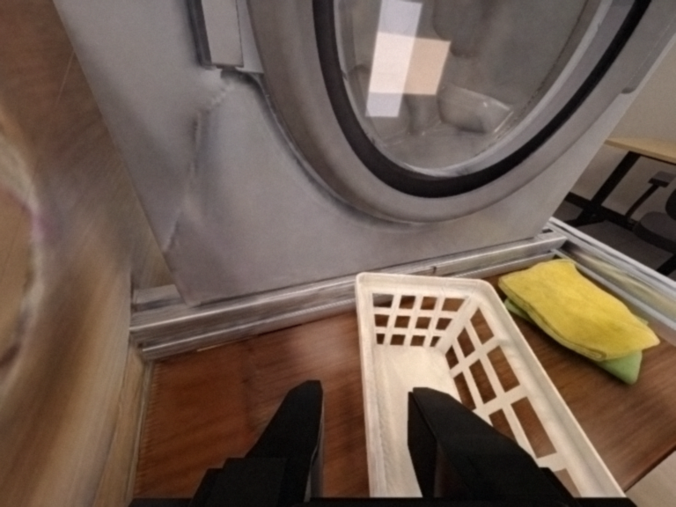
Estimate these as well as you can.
* **estimated depth of the yellow cloth located at (575,299) (mm):** 252
* **the white plastic basket located at (395,363)/the surface at (222,217) closer to camera:** surface at (222,217)
* **the surface at (183,424) depth (mm):** 158
* **the yellow cloth located at (575,299) / the white plastic basket located at (395,363) distance (mm):** 199
* **the surface at (342,202) range from camera (mm):** 178
* **the surface at (507,393) depth value (mm):** 150
* **lens-to-surface at (237,363) distance (mm):** 190
* **more distant: the surface at (416,359) or the surface at (270,237):** surface at (416,359)
